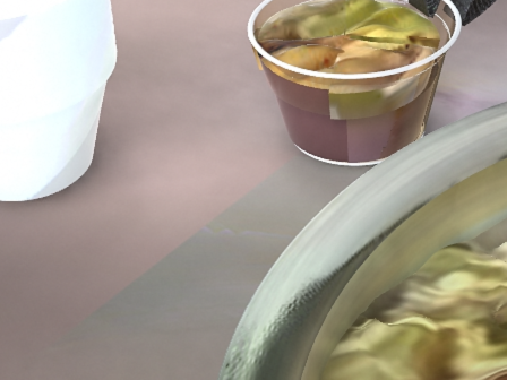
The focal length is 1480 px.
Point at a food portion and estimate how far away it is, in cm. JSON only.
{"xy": [333, 20], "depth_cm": 103.6}
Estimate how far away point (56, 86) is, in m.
0.940
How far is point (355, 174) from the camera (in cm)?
100.9
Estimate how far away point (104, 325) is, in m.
0.891
